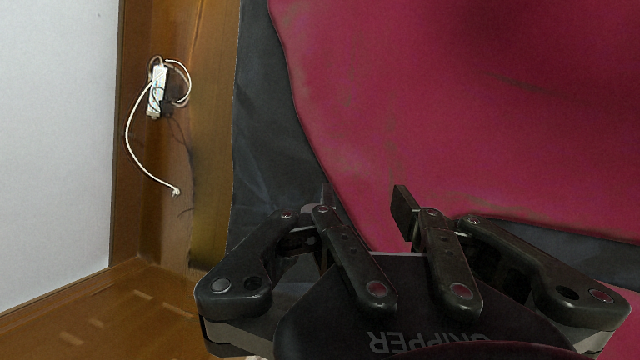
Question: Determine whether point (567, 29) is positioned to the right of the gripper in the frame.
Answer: yes

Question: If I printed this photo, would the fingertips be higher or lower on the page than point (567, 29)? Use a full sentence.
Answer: In the photo, the fingertips appear lower than point (567, 29).

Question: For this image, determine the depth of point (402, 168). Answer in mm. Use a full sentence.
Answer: The estimated depth of point (402, 168) from the camera is 313 mm.

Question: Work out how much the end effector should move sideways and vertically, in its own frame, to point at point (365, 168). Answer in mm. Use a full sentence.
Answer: Move the gripper 31 mm to the right and 35 mm down.

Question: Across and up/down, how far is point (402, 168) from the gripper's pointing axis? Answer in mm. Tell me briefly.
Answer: You'd move 77 mm to the right and 30 mm down.

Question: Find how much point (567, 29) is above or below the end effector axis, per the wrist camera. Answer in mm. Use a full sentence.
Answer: For the arm to point straight at point (567, 29), its up/down shift in the gripper's own frame is 124 mm up.

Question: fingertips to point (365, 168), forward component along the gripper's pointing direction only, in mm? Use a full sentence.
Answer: Ignoring sideways offset, point (365, 168) is ahead of the fingertips along the tool axis by 152 mm.

